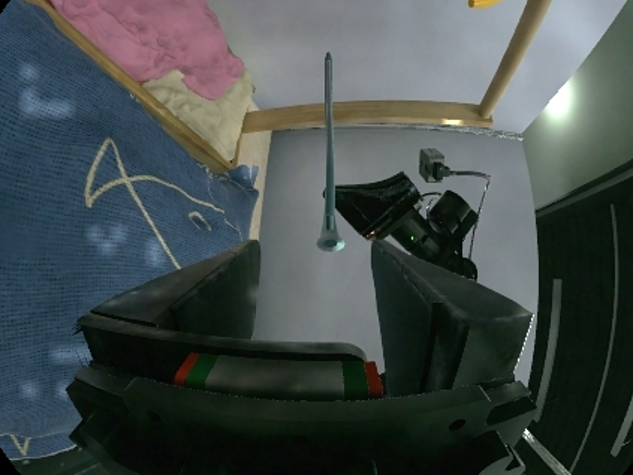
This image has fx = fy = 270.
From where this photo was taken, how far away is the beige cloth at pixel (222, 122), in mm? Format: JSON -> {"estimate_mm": 429}
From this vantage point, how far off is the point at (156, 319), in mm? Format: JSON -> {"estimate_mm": 44}
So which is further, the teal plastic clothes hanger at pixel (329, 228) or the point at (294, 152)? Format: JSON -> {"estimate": "point at (294, 152)"}
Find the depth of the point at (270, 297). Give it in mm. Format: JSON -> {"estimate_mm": 828}
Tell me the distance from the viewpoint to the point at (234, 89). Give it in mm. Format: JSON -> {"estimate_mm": 440}
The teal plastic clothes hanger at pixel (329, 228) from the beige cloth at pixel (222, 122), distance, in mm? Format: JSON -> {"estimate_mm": 370}
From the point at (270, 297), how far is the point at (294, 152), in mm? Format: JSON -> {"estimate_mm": 493}
